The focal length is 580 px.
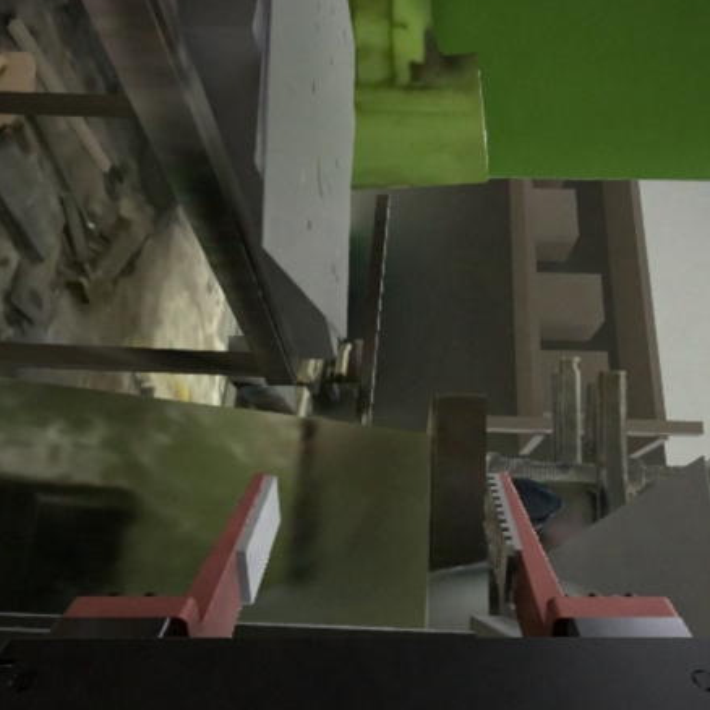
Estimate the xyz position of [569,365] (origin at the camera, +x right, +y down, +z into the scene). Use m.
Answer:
(0.263, 0.014, 0.691)

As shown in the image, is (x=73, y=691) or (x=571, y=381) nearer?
(x=73, y=691)

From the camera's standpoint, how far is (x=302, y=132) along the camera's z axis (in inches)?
11.97

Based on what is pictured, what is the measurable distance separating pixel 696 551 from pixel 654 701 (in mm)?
160

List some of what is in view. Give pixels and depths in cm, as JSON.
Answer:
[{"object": "metal bar", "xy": [611, 399], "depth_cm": 53.9}]

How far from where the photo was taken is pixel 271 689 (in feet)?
0.32

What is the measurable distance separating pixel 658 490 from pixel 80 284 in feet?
3.96

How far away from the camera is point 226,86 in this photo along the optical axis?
25.3 cm

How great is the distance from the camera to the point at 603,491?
512mm

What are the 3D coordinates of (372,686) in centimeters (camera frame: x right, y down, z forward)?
(0.3, 5.8, 9.8)

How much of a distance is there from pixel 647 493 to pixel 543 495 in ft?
0.92

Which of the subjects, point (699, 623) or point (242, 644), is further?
point (699, 623)

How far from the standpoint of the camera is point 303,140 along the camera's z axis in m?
0.31

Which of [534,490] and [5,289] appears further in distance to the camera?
[5,289]

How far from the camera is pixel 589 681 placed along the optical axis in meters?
0.10

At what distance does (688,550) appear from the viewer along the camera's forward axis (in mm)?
229

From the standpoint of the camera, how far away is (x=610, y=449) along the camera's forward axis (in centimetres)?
52.4

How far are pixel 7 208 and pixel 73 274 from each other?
7.42 inches
